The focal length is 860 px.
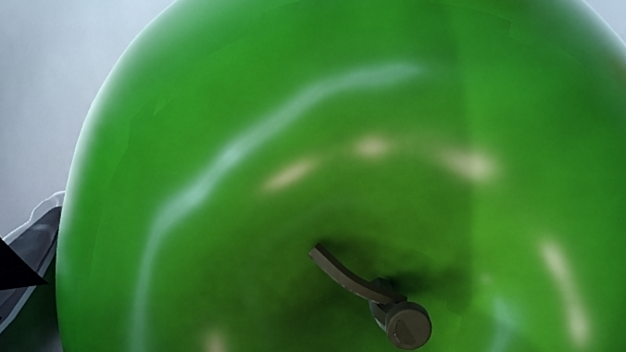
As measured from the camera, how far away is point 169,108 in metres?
0.085

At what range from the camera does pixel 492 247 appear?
0.086 m

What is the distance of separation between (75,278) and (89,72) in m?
0.070

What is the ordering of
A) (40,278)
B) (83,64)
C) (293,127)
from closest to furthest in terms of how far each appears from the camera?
(40,278) → (293,127) → (83,64)

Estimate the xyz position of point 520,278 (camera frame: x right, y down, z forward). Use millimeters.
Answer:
(21, 10, 87)

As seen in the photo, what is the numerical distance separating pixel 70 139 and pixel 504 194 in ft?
0.322

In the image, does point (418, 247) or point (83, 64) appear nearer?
point (418, 247)

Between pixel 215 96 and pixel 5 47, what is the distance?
8.5 centimetres

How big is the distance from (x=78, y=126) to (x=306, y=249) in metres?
0.084

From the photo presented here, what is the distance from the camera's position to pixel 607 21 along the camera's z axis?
152 millimetres

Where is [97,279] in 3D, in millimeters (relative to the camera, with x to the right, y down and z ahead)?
(-22, 11, 90)

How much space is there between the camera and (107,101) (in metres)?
0.092

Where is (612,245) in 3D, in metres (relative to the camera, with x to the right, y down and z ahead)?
(0.030, 0.007, 0.086)

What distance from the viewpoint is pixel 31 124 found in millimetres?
158

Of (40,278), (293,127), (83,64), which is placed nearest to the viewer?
(40,278)

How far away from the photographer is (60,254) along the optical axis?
0.325 ft

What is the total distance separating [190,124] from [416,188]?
0.90 inches

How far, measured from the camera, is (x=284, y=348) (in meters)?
0.091

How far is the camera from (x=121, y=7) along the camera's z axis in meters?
0.152

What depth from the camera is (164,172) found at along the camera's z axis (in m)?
0.084

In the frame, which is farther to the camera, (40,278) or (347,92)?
(347,92)

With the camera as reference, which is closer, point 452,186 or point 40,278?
point 40,278

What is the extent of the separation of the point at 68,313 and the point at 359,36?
4.4 cm
